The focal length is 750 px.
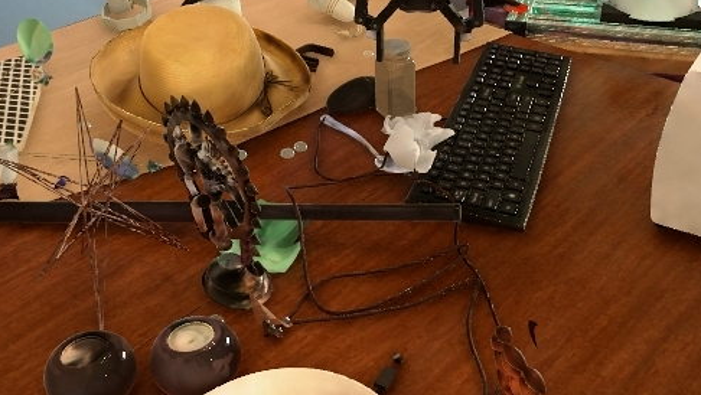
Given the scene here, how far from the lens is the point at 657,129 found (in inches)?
39.39

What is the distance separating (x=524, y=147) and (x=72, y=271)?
0.555 meters

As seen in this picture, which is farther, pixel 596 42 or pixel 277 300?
pixel 596 42

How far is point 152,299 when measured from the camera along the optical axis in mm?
778

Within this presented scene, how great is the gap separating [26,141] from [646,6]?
1001 mm

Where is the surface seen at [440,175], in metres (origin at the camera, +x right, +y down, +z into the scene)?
(0.108, -0.027, 0.899)

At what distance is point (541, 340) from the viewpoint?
70.3cm

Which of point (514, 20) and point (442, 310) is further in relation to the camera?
point (514, 20)

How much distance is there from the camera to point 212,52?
976 mm

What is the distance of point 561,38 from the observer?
51.48 inches

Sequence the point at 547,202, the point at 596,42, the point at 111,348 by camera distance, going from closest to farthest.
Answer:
the point at 111,348 → the point at 547,202 → the point at 596,42

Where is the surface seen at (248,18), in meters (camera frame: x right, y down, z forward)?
(-0.188, -0.333, 1.387)

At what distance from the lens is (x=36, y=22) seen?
1004 mm

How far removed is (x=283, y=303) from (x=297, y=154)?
0.282 metres

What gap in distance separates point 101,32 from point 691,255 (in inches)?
41.69

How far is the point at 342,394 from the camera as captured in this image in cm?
63.6

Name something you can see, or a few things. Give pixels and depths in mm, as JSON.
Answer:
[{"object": "dark candle holder", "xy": [194, 366], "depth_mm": 631}, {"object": "black keyboard", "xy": [482, 163], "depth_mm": 920}, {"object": "dark metallic statuette", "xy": [241, 270], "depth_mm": 762}, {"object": "crumpled white paper", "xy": [404, 136], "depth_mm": 908}, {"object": "metal spoon", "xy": [388, 167], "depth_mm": 954}]

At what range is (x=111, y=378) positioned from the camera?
0.637 m
